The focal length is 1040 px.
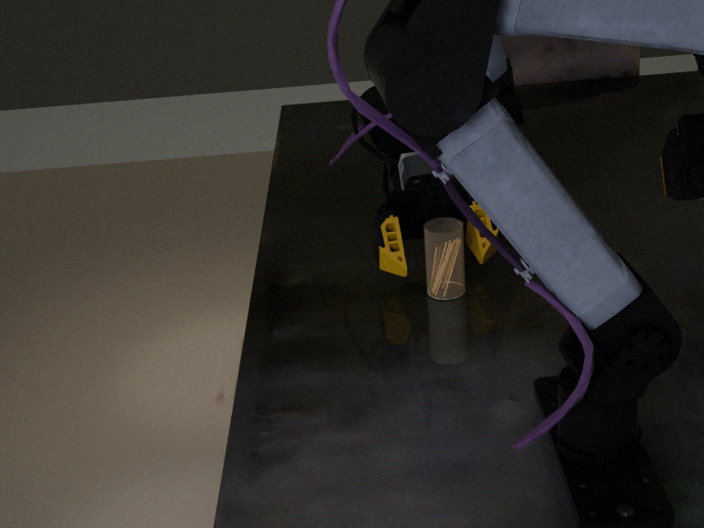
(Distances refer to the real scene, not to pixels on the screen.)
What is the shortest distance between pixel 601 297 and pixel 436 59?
0.225 m

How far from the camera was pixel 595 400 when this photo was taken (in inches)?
30.36

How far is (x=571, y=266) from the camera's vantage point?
740 mm

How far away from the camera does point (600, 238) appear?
29.14 inches

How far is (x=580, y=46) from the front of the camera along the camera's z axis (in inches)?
72.32

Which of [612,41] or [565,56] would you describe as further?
[565,56]

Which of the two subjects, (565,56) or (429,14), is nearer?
(429,14)

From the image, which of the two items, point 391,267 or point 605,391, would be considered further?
point 391,267

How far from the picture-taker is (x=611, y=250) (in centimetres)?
75.0

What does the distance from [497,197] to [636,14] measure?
14.9 cm

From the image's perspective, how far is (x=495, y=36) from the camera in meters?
1.282

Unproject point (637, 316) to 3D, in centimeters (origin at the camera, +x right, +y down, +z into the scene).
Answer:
(20.8, 3.8, 75.4)

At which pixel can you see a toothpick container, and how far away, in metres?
(438, 233), 1.086 metres

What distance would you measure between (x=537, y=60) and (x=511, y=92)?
0.577 meters

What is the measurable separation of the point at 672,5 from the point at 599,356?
25.5 centimetres

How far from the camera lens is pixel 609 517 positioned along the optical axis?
2.476 ft

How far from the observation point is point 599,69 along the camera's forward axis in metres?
1.848

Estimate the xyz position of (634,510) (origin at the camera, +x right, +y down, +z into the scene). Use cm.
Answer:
(20.7, 18.0, 76.0)
